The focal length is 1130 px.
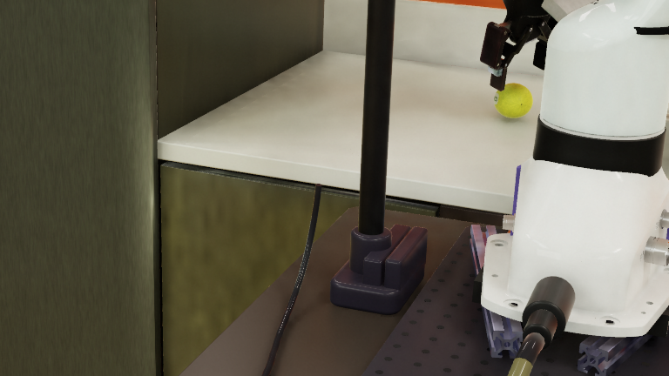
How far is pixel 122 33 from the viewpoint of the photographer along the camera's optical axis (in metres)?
1.421

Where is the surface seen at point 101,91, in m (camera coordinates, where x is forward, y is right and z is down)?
(1.458, -0.300, -0.124)

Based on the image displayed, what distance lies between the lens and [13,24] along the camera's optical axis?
147.3 centimetres

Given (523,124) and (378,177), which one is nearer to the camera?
(378,177)

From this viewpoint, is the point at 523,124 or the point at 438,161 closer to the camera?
the point at 438,161

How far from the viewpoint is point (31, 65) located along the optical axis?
1.483 meters

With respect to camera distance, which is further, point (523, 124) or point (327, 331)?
point (523, 124)

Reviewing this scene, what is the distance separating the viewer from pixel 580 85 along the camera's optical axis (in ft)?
3.166

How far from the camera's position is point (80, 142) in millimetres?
1494

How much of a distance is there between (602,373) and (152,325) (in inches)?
30.70

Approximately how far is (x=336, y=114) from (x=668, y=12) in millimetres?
742

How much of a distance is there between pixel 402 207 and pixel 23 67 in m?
0.535

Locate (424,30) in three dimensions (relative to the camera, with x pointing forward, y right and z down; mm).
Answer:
(1932, 154, -269)

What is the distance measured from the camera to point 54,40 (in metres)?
1.458

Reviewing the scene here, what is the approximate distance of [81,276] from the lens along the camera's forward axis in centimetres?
156.3

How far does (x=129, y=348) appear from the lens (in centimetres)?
157.3

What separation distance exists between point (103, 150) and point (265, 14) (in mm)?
391
